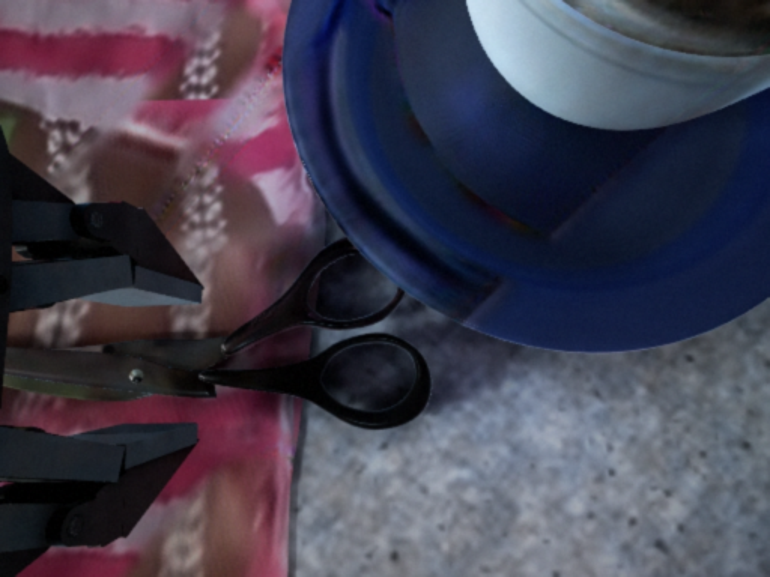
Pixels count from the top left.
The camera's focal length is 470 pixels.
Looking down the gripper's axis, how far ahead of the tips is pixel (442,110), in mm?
Roughly 20 millimeters ahead of the tips.
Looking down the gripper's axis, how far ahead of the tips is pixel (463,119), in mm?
Roughly 21 millimeters ahead of the tips.
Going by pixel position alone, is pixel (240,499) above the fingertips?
No.
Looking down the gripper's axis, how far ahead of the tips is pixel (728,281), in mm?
Roughly 10 millimeters ahead of the tips.
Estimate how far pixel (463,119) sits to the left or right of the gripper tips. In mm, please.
Around 102 millimeters to the right.
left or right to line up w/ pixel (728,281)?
I'm going with right.
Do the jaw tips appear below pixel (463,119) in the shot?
Yes.
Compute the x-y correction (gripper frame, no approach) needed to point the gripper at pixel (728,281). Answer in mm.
The gripper should go 184 millimeters to the right and 26 millimeters up.
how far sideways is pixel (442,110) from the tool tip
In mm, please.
From here, 95 millimeters to the right.
